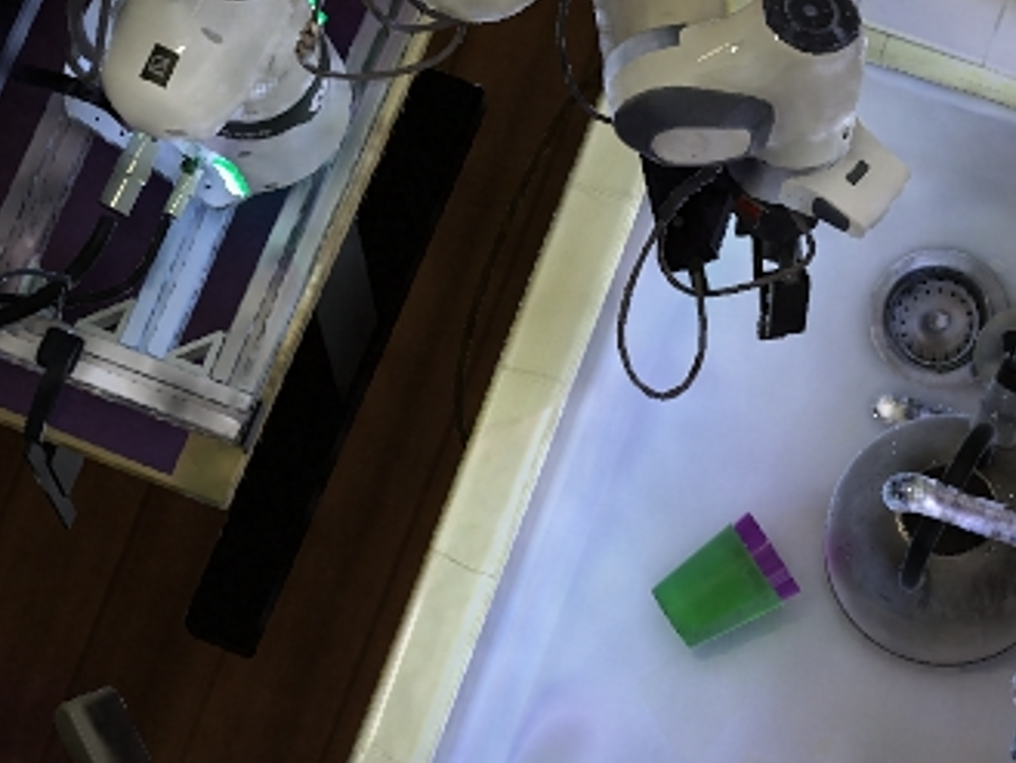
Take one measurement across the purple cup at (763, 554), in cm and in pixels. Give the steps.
Real size ≈ 7.2 cm
Edges: (740, 519), (791, 595)
Apparent size = √((791 − 740)² + (595 − 519)²) = 92 px
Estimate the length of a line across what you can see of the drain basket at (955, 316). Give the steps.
Real size ≈ 8.2 cm
Edges: (914, 364), (958, 274)
Apparent size = √((958 − 914)² + (364 − 274)²) = 100 px
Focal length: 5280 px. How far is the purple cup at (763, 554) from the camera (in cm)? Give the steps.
Distance = focal length × real size / apparent size = 5280 × 7.2 / 92 = 413.2 cm
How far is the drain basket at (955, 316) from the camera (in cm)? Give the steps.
Distance = focal length × real size / apparent size = 5280 × 8.2 / 100 = 433.0 cm
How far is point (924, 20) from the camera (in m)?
4.153
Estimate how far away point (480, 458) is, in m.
4.073
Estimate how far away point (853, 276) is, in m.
4.296
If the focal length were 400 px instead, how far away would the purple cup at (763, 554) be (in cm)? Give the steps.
Distance = focal length × real size / apparent size = 400 × 7.2 / 92 = 31.3 cm
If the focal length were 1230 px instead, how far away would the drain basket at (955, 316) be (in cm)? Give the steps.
Distance = focal length × real size / apparent size = 1230 × 8.2 / 100 = 100.9 cm
